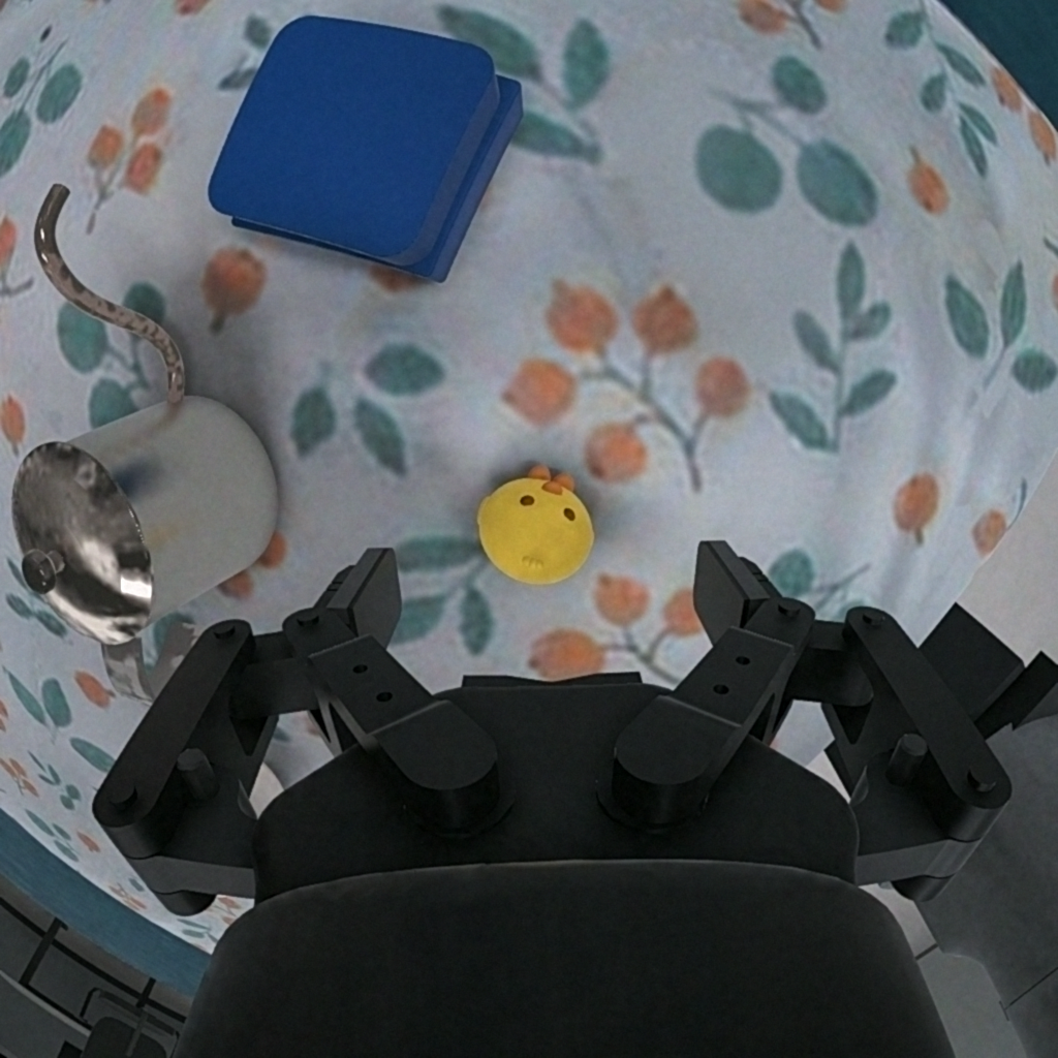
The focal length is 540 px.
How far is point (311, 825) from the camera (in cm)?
5.8
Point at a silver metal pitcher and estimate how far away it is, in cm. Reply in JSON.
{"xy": [212, 500], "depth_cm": 14.8}
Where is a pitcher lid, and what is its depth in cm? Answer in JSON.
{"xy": [97, 565], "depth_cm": 11.4}
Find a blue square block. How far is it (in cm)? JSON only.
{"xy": [386, 98], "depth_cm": 10.1}
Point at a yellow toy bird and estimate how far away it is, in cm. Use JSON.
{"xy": [542, 518], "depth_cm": 15.7}
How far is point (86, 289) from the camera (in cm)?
10.2
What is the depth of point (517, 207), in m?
0.150
